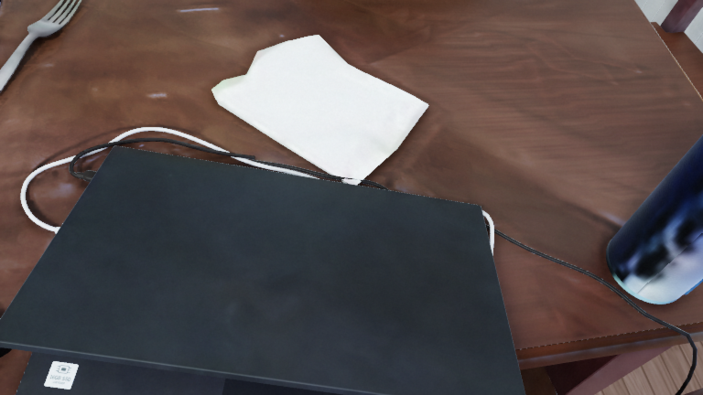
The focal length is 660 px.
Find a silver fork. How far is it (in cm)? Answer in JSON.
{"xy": [48, 29], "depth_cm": 65.0}
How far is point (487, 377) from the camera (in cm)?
42.3
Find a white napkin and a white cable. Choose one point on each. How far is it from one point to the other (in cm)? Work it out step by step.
White napkin: at (369, 128), depth ~ 63.9 cm
White cable: at (35, 220), depth ~ 51.9 cm
Offset in the image plane ~ 28.1 cm
Depth offset = 63.9 - 51.9 = 12.0 cm
Total distance = sqrt(offset in the image plane**2 + depth offset**2) = sqrt(28.1**2 + 12.0**2) = 30.6 cm
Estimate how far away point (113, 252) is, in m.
0.456
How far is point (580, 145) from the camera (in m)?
0.683
